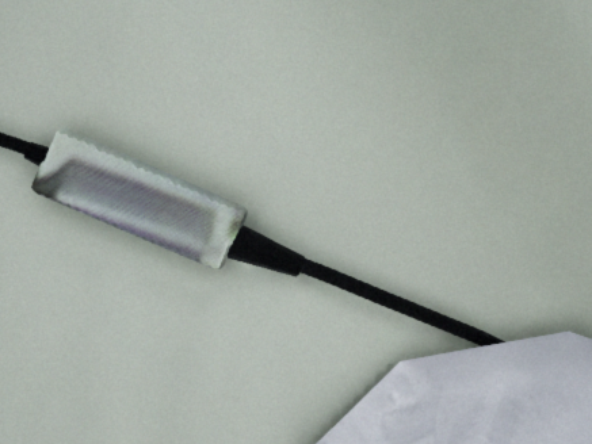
### Need depth of the black cable near (121, 182) from the camera. [centimeters]
22.6 cm

### Quick check: how far is the point at (401, 405) from the black cable near (121, 182) in centimeters?
13.9 cm

### i need the depth for the point at (401, 405)
[centimeters]
24.0 cm

### camera to the point at (301, 271) distance pls
[centimeters]
24.6 cm

### How much distance separates the camera from the point at (468, 414) in centimeters?
24.2 cm

